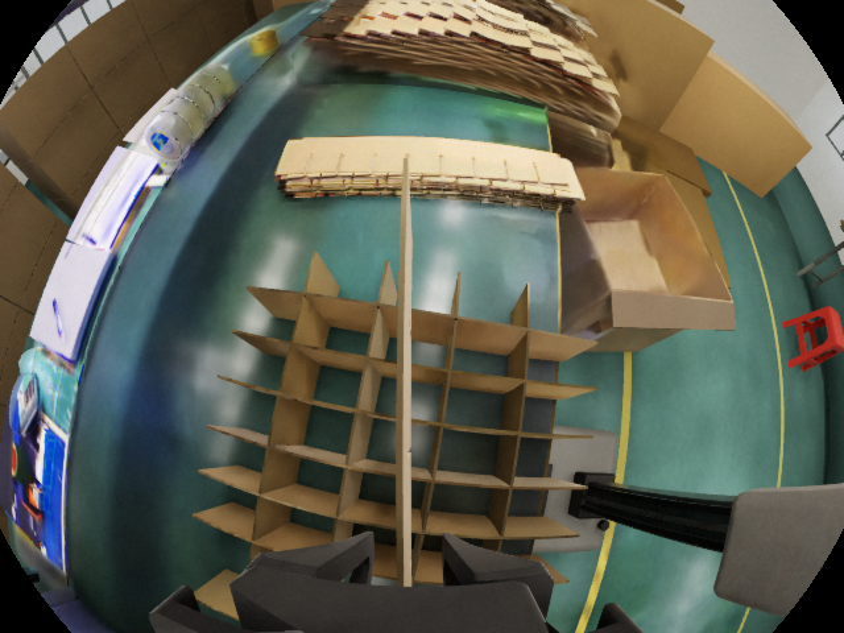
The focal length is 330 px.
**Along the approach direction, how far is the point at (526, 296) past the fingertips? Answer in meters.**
0.220 m

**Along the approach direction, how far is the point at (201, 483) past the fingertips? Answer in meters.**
0.242 m

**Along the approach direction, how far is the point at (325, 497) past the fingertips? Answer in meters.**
0.220 m

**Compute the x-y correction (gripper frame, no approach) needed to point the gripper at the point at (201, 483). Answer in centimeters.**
31.3 cm left; 10.3 cm down

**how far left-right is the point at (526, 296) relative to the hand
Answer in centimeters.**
12.9 cm right

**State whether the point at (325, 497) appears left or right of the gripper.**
Left

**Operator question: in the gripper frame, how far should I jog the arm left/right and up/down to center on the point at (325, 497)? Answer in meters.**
0.108 m left; 0.079 m down

